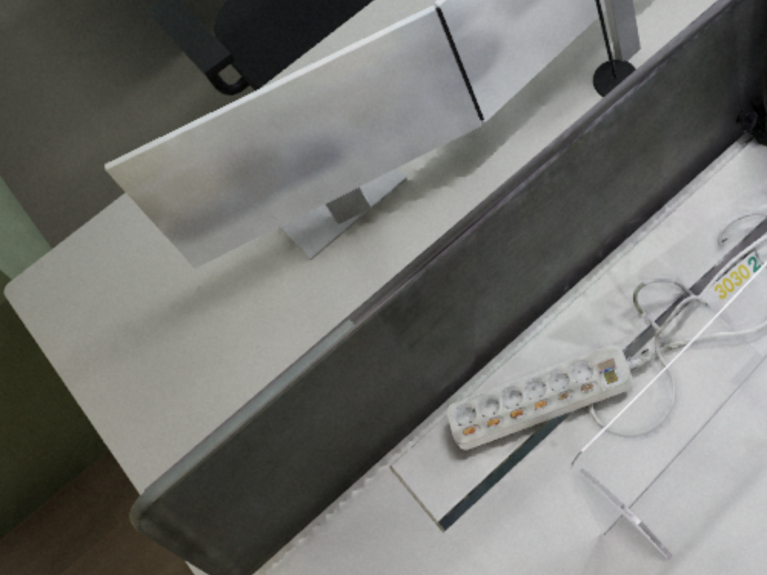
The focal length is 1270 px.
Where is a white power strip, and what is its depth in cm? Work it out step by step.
Pixel: (491, 405)
Opposite edges: (451, 429), (640, 359)
Size in the image = √((640 - 451)² + (429 - 359)²) = 202 px
Physical size ≈ 33.5 cm
Distance from the camera = focal length · physical size / size in the image = 1270 · 33.5 / 202 = 210.6 cm
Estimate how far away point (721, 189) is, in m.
2.318
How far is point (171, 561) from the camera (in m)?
2.853
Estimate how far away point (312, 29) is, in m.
3.015
